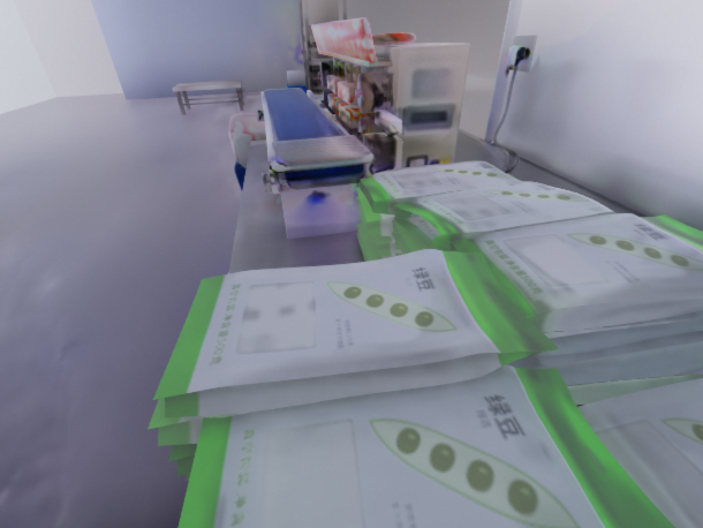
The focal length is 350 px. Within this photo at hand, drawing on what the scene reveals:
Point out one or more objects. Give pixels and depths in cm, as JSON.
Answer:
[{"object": "finished pack", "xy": [428, 181], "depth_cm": 51.9}]

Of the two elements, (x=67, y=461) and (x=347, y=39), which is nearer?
(x=347, y=39)

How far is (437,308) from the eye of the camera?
0.920ft

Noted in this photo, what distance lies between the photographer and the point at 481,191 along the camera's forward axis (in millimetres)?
471

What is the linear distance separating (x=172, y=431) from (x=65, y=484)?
118.4cm

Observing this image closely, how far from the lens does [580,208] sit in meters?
0.406

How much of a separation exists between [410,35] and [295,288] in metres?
0.776

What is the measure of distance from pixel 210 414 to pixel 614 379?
0.356m

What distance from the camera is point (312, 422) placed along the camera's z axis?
23.4cm

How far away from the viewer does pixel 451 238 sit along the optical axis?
1.245 ft

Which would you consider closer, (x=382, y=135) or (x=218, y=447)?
(x=218, y=447)

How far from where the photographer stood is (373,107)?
2.239 ft

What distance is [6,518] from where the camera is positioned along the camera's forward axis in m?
0.953

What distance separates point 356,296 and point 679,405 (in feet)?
0.997

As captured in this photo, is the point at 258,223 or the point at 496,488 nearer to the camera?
the point at 496,488

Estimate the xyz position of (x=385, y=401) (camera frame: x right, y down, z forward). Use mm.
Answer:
(24, 96, 242)

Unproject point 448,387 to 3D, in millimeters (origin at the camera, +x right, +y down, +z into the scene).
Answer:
(69, 88, 246)

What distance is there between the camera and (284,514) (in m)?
0.191
